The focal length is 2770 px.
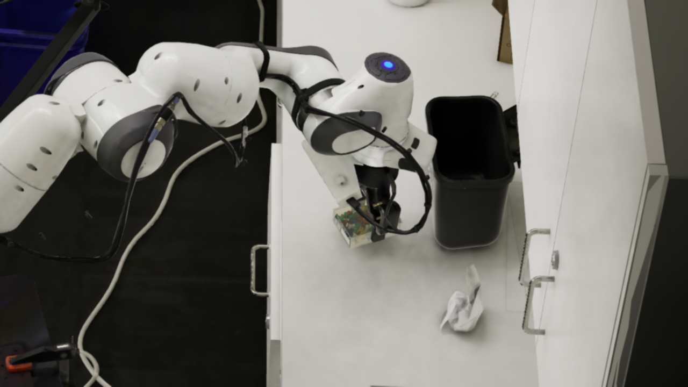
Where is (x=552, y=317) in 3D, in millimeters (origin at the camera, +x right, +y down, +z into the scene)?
(260, 156, 3460)

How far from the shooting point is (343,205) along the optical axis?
414.0 cm

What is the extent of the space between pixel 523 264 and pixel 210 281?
1941mm

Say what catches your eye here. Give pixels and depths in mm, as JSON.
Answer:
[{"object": "cabinet door", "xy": [616, 130], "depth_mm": 2993}, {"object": "crumpled white paper", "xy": [458, 310], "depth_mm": 4200}]

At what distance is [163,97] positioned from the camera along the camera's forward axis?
3.819 m

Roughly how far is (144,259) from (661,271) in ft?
8.797

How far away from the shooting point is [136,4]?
596.1 cm

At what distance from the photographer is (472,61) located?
4646 millimetres

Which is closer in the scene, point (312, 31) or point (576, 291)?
point (576, 291)

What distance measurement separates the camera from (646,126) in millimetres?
2819

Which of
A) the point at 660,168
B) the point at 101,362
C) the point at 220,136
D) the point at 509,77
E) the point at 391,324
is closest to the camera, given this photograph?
the point at 660,168

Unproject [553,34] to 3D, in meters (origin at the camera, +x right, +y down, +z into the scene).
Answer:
(0.268, -0.204, 3.543)

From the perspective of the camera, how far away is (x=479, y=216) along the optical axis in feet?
14.048

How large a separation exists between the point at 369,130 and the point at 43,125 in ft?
1.672

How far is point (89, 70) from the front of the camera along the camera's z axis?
12.608 ft

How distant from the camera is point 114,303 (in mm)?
5369

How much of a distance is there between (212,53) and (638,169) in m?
1.155

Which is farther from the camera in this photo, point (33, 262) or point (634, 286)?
point (33, 262)
